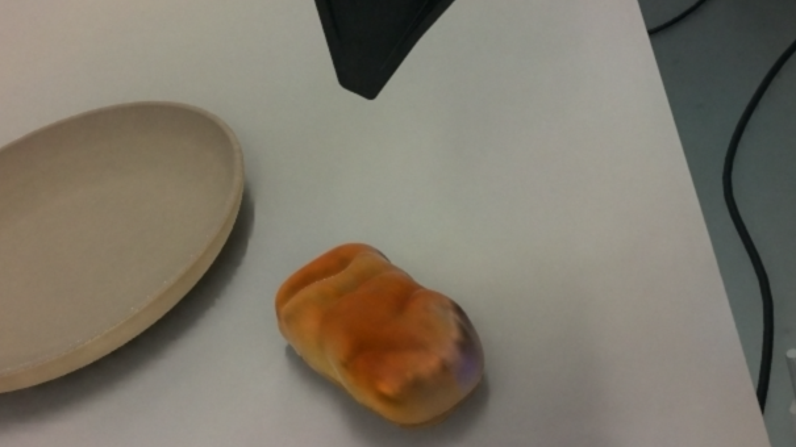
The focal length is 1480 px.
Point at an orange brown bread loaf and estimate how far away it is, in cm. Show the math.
Location: (425, 379)
Edge pixels: (341, 389), (418, 284)
Size in pixels = sqrt((418 - 341)**2 + (389 - 284)**2) = 130 px
Physical size ~ 5.5 cm
Depth = focal length * physical size / size in pixels = 1480 * 5.5 / 130 = 62.6 cm
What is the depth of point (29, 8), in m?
1.096
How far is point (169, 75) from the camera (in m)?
0.936
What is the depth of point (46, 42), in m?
1.039
